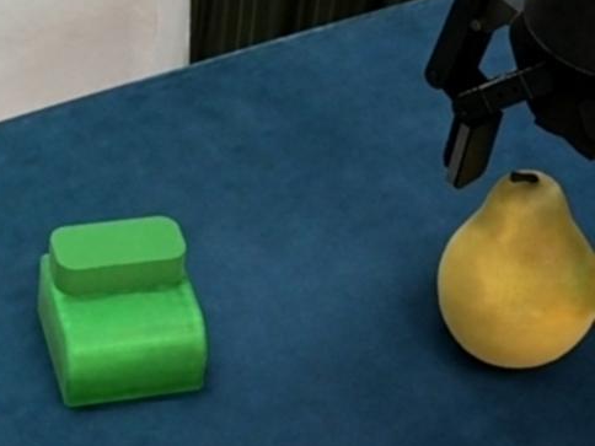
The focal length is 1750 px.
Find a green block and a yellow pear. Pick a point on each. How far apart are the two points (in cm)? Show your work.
Green block: pixel (145, 324), depth ≈ 76.8 cm
Yellow pear: pixel (530, 241), depth ≈ 77.2 cm
Difference across the image ≈ 17.4 cm
Depth difference = 77.2 - 76.8 = 0.4 cm
Distance = √(difference across the image² + depth difference²) = √(17.4² + 0.4²) = 17.4 cm
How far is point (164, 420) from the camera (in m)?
0.774
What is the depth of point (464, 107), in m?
0.776
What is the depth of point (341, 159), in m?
0.917
